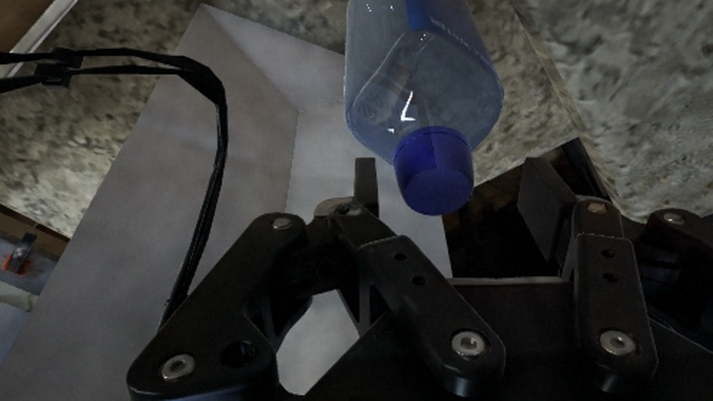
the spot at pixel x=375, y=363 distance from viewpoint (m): 0.08
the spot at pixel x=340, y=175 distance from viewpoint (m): 0.24
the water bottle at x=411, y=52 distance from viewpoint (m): 0.18
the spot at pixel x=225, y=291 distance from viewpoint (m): 0.10
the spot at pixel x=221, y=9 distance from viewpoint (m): 0.31
